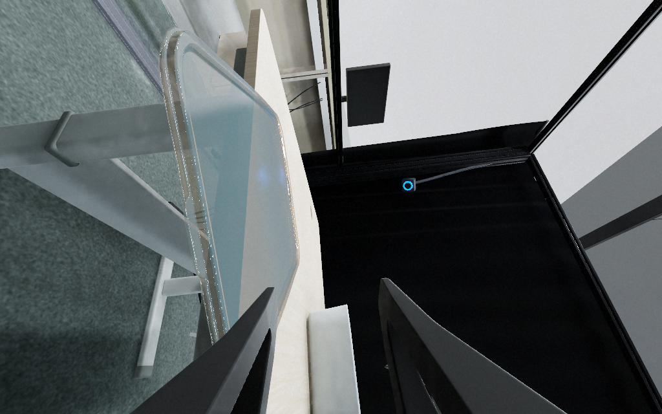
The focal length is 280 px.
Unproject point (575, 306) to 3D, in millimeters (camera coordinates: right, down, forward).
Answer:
(1324, 541, 1499)

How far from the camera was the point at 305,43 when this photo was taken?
1589mm

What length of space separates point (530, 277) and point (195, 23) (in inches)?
95.37

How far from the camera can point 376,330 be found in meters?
1.56

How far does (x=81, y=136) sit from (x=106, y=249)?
1.989 ft

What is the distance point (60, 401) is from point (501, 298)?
72.22 inches

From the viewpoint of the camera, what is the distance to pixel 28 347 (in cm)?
58.5

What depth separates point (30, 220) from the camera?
0.62 meters

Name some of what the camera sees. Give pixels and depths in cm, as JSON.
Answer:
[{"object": "clear plastic box lid", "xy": [235, 249], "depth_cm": 19.6}, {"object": "divided plastic box", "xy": [328, 329], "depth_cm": 49.8}]

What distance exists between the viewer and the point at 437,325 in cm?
7.3

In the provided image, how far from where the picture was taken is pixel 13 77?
2.021ft

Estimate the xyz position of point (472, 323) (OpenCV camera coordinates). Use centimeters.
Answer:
(79.2, 64.8, 154.6)

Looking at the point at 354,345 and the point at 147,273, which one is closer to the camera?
the point at 147,273

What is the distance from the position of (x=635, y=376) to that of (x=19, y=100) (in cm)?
241.9

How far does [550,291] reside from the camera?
156.1cm

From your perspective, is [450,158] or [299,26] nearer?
[299,26]

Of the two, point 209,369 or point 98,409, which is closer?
point 209,369

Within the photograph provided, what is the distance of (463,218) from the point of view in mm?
1808
